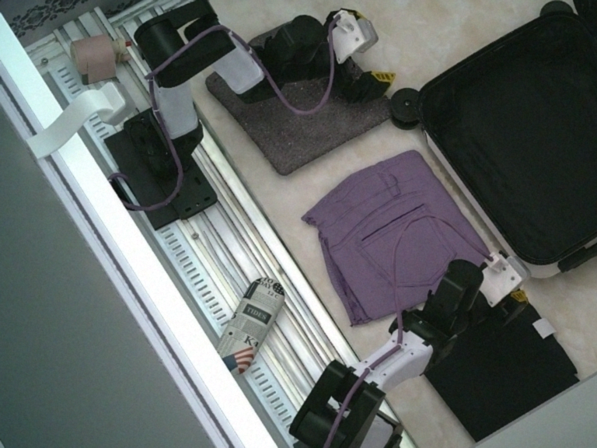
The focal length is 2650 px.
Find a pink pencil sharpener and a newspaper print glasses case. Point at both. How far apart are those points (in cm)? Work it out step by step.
Pink pencil sharpener: pixel (89, 61), depth ≈ 430.3 cm
Newspaper print glasses case: pixel (232, 344), depth ≈ 414.5 cm
Gap in the image plane ≈ 51.4 cm
Depth gap = 430.3 - 414.5 = 15.8 cm
Straight-line distance = √(gap in the image plane² + depth gap²) = √(51.4² + 15.8²) = 53.8 cm
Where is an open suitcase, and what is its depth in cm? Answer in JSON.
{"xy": [535, 145], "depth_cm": 429.8}
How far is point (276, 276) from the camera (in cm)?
425.2
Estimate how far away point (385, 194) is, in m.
4.280
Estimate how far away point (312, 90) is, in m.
4.330
